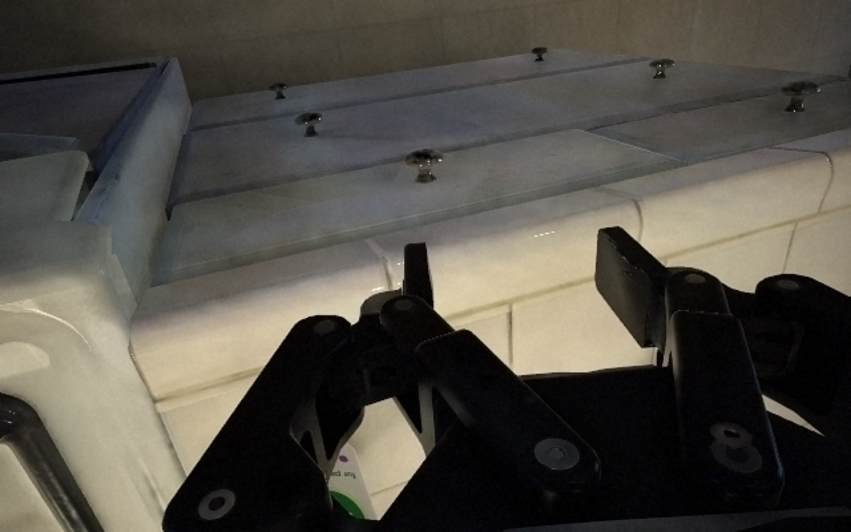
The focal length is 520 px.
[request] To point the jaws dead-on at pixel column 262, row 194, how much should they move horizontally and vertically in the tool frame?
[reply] left: 14.4cm; down: 5.3cm
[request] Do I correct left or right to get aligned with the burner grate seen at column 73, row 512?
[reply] left
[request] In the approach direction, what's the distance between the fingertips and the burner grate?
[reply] 3.2cm
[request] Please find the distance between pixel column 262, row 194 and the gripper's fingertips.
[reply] 28.3cm
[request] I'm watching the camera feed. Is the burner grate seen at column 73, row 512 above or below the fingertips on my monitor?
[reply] below
